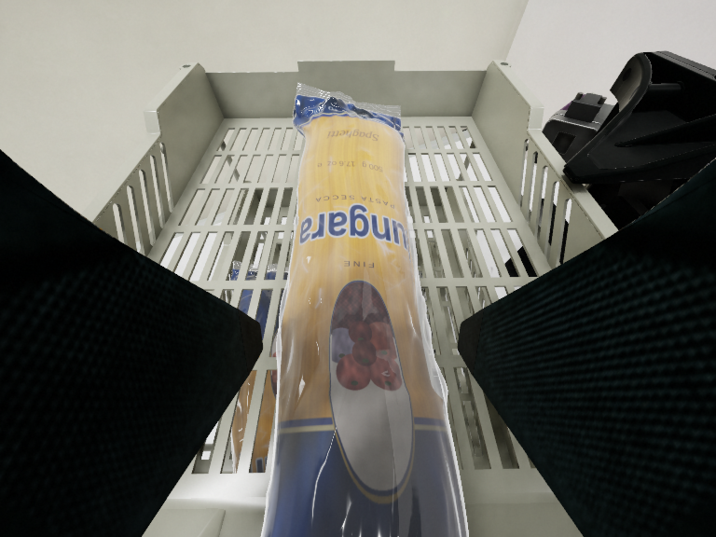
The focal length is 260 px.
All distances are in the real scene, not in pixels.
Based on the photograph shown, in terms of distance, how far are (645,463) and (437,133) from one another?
23.3 centimetres

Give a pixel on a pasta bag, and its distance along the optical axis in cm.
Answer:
(344,271), 9.9 cm

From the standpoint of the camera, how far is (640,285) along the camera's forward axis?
0.120ft

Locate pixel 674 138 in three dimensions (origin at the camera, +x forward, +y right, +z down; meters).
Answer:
(0.125, 0.153, -0.063)

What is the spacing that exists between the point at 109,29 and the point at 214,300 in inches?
15.79

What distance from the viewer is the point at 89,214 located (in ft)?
0.389

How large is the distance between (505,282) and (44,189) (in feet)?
0.517

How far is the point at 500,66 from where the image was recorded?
0.624 feet

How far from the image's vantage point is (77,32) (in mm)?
264

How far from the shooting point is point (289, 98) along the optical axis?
221mm

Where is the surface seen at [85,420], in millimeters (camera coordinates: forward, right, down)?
(37, -39, 22)

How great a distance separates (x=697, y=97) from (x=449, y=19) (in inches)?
17.88

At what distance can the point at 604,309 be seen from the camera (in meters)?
0.042

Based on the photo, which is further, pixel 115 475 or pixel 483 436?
pixel 483 436

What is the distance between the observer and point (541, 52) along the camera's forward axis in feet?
1.641

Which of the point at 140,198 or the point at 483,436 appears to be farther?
the point at 140,198

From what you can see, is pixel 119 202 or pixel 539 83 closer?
pixel 119 202

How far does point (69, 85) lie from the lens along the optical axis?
28.7cm
